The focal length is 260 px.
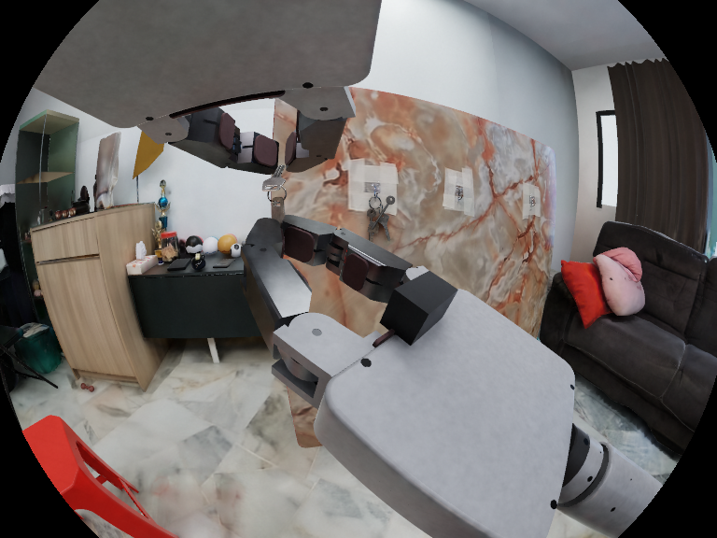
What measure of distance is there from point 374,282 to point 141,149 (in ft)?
5.41

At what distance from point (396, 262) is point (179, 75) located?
7.63 inches

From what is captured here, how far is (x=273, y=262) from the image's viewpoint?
162mm

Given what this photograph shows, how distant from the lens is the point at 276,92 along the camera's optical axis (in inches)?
4.06

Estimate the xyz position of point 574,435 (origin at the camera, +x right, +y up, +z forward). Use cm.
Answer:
(12.2, -9.4, 8.7)

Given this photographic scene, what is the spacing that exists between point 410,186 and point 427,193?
0.149 feet

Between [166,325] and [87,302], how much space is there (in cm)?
45.3

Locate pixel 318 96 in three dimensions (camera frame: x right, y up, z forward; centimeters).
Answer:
(-2.1, 9.1, 11.4)

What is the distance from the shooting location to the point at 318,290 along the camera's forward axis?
0.52m

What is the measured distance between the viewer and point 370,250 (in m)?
0.21

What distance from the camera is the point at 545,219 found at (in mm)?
692

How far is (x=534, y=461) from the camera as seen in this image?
76 millimetres

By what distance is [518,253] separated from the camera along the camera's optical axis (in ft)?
2.21

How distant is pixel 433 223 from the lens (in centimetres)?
56.4

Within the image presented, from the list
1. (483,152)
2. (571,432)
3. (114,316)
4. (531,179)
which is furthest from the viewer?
(114,316)

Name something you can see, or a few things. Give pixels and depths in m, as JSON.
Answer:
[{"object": "wooden cabinet drawer", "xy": [83, 230], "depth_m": 0.647}, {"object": "red cushion", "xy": [593, 293], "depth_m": 0.956}, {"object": "greyish-beige ornament", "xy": [106, 158], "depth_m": 0.801}, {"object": "wooden cabinet door", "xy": [77, 306], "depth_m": 0.697}, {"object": "small cushion", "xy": [629, 257], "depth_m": 0.828}, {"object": "pink cushion", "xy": [621, 283], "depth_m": 0.847}]

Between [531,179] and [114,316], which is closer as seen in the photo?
[531,179]
